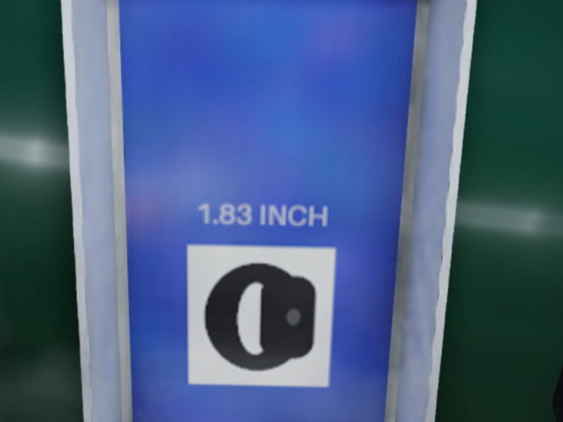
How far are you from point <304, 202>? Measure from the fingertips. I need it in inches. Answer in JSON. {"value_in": 1.7}
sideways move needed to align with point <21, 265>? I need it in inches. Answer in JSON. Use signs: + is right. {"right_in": -2.2}
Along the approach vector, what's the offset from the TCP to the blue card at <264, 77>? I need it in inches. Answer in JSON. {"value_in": 1.9}
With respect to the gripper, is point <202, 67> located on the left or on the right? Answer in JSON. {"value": "left"}
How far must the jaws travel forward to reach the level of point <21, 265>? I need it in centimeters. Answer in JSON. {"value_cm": 4.2}
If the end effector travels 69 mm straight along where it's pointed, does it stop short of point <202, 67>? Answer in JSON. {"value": false}
